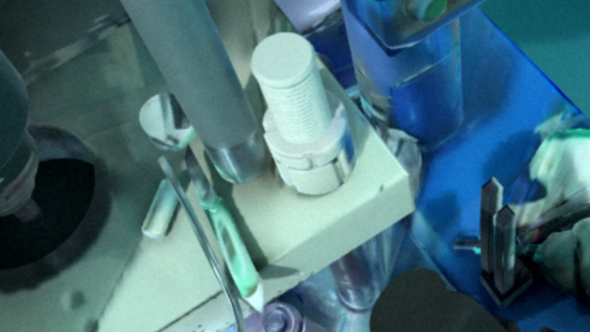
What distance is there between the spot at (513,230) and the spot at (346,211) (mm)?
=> 134 mm
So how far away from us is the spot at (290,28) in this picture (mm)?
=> 662 mm
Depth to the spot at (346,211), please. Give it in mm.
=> 588 mm
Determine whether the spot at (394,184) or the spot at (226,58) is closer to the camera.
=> the spot at (226,58)
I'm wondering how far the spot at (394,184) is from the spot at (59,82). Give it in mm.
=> 265 mm
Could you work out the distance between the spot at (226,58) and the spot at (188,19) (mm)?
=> 56 mm
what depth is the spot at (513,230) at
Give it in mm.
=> 643 mm
